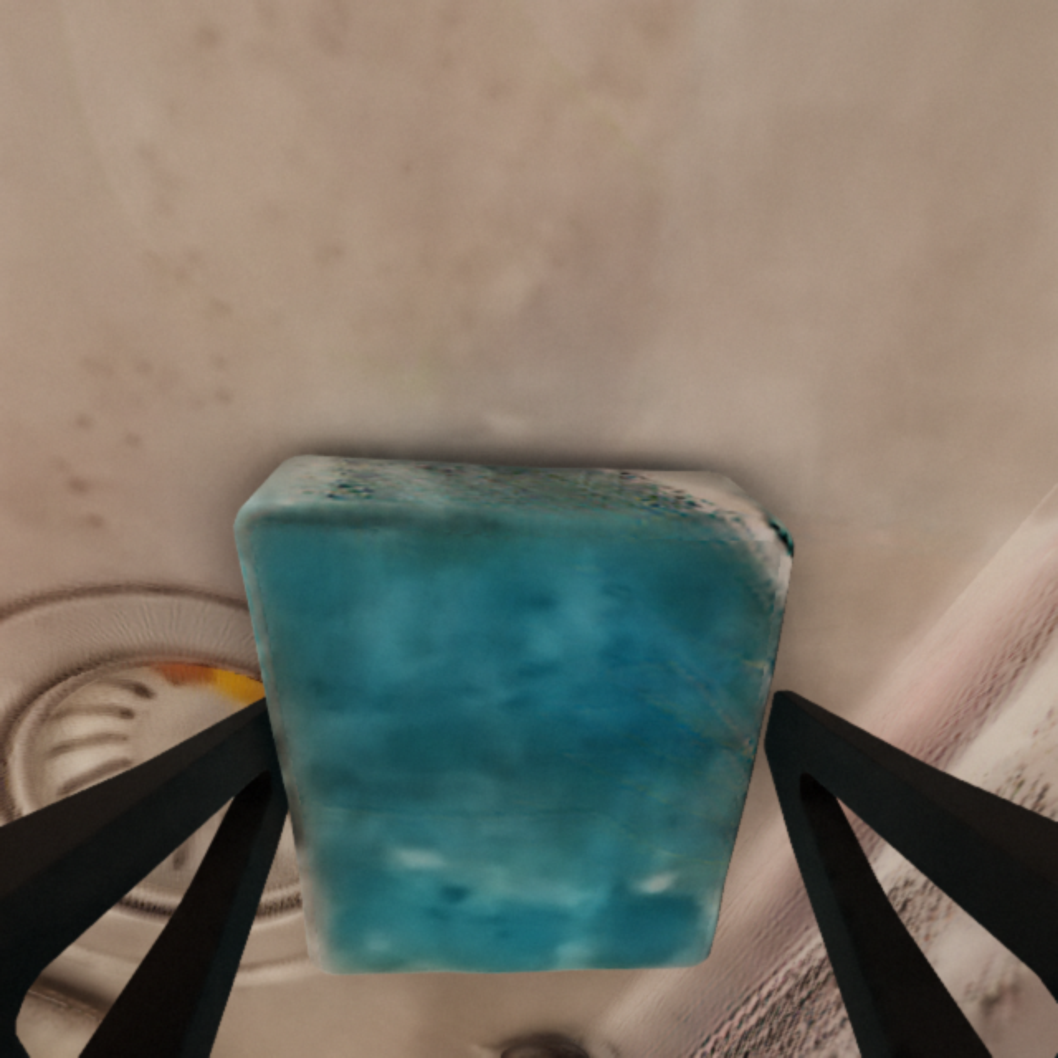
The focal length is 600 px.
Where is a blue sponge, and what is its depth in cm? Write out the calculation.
Position in the image: (589, 734)
Endpoints: (269, 712), (760, 733)
Apparent span = √((760 - 269)² + (733 - 712)²) = 491 px
True span ≈ 7.8 cm
Distance = focal length · true span / apparent span = 600 · 7.8 / 491 = 9.5 cm
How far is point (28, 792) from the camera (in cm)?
13.4
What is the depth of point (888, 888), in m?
0.140
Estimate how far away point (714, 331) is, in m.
0.097
